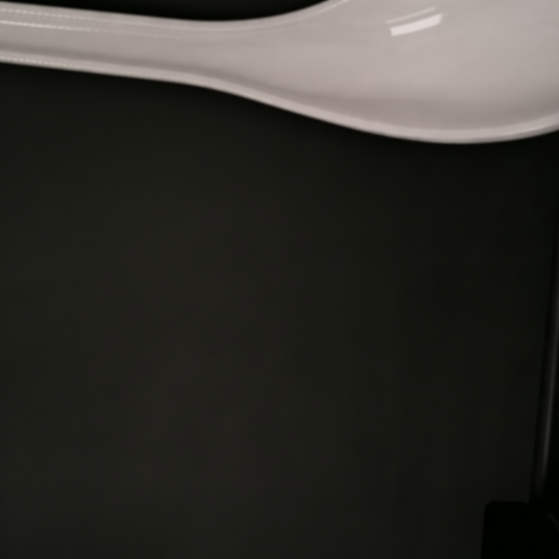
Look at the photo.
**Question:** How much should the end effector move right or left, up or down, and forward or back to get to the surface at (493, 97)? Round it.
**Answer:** left: 0 centimetres, up: 7 centimetres, forward: 4 centimetres

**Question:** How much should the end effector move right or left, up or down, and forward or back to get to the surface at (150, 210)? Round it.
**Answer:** left: 7 centimetres, up: 5 centimetres, forward: 7 centimetres

